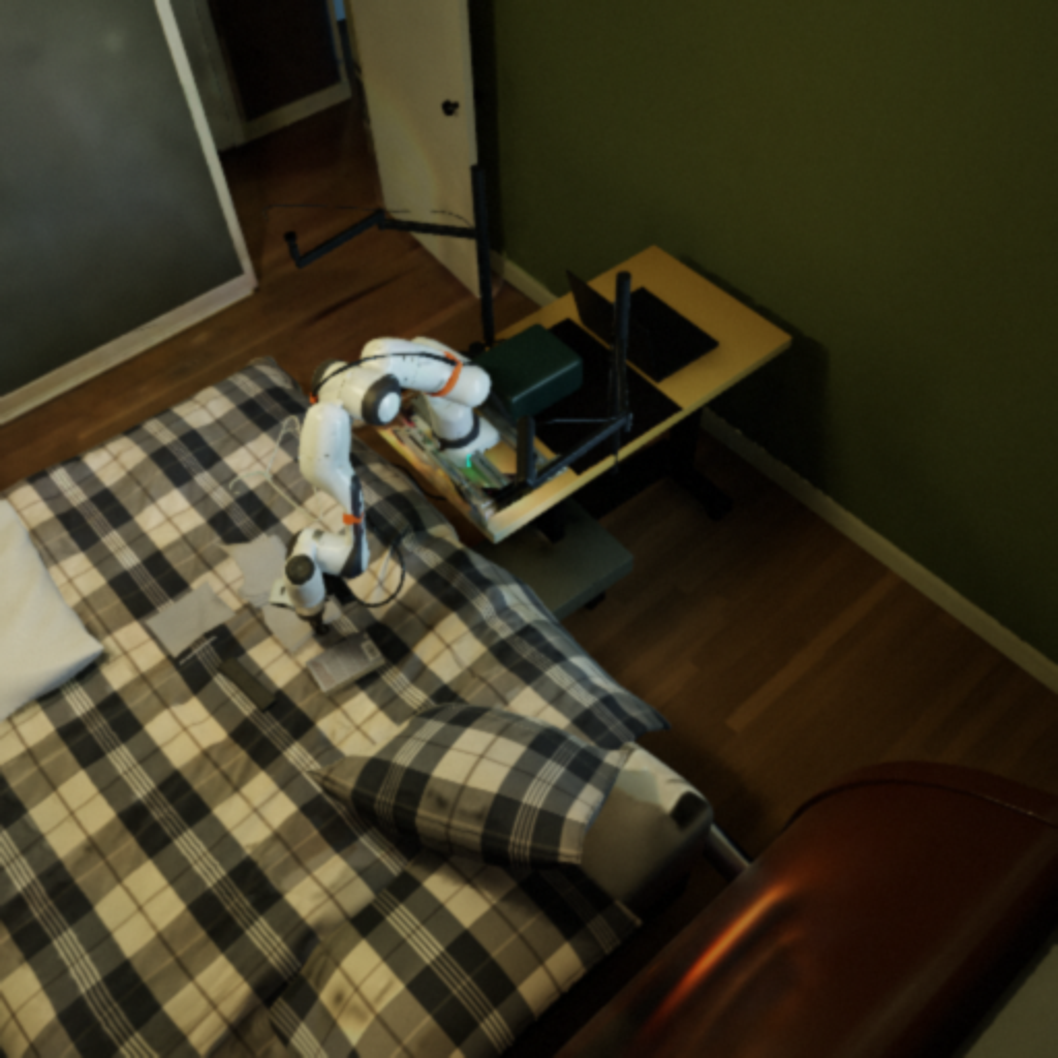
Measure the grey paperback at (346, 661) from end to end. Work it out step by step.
Real size ≈ 17.1 cm
Edges: (315, 679), (375, 645)
Size in pixels = √((375 − 315)² + (679 − 645)²) = 69 px
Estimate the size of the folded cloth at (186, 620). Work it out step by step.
Real size ≈ 18.9 cm
Edges: (159, 640), (220, 597)
Size in pixels = √((220 − 159)² + (640 − 597)²) = 75 px
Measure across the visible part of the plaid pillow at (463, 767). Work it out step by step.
Real size ≈ 34.1 cm
Edges: (437, 849), (484, 707)
Size in pixels = √((484 − 437)² + (849 − 707)²) = 150 px
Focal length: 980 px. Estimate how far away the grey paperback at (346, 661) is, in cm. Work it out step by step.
Distance from the camera = focal length × real size ÷ size in pixels = 980 × 17.1 ÷ 69 = 242.9 cm
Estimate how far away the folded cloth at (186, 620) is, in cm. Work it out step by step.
Distance from the camera = focal length × real size ÷ size in pixels = 980 × 18.9 ÷ 75 = 247.0 cm
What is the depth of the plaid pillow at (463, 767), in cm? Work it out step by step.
Distance from the camera = focal length × real size ÷ size in pixels = 980 × 34.1 ÷ 150 = 222.8 cm
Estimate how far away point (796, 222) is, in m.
2.901
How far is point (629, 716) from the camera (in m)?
2.465
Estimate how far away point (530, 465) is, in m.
1.930
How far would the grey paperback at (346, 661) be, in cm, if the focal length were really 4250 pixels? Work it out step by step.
Distance from the camera = focal length × real size ÷ size in pixels = 4250 × 17.1 ÷ 69 = 1053.3 cm
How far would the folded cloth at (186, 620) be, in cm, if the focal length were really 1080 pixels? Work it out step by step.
Distance from the camera = focal length × real size ÷ size in pixels = 1080 × 18.9 ÷ 75 = 272.2 cm
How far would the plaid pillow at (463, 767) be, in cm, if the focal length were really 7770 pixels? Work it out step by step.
Distance from the camera = focal length × real size ÷ size in pixels = 7770 × 34.1 ÷ 150 = 1766.4 cm
